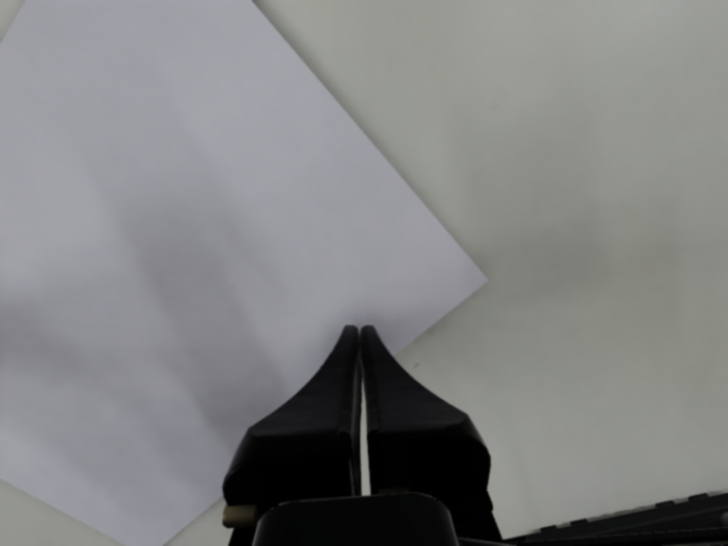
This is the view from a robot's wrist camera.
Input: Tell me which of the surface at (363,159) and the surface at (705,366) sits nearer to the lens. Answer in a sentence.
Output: The surface at (363,159) is closer to the camera.
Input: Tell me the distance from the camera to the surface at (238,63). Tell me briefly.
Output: 4.1 in or so.
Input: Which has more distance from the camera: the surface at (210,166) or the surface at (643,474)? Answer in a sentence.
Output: The surface at (643,474) sits farther back.
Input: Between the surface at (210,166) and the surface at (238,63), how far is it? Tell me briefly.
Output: Straight line: 1.5 in.
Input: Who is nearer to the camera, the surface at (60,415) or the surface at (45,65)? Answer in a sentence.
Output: The surface at (45,65) is closest.
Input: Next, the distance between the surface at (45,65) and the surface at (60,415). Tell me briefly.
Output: About 6.8 in apart.
